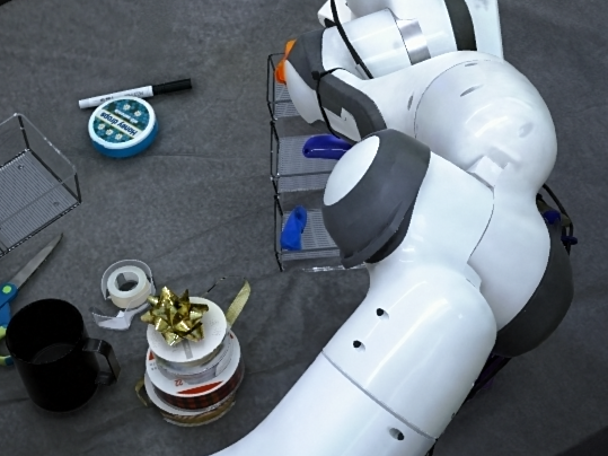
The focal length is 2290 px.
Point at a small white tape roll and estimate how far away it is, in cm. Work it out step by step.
Location: (121, 274)
Edges: (107, 328), (140, 260)
Size in the image = sqrt((140 - 107)**2 + (328 - 260)**2) = 76 px
Real size ~ 8.3 cm
Depth = focal length * real size / size in the image = 2290 * 8.3 / 76 = 250.1 cm
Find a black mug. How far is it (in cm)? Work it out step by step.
Location: (42, 360)
Edges: (35, 301), (86, 404)
Size in the image = sqrt((86 - 35)**2 + (404 - 301)**2) = 115 px
Real size ~ 11.9 cm
Depth = focal length * real size / size in the image = 2290 * 11.9 / 115 = 237.0 cm
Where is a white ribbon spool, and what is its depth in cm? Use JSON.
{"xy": [214, 343], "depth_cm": 230.4}
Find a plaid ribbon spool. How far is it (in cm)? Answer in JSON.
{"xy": [182, 392], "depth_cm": 232.0}
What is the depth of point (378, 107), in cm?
198.7
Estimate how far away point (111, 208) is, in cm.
257.1
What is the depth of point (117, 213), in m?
2.562
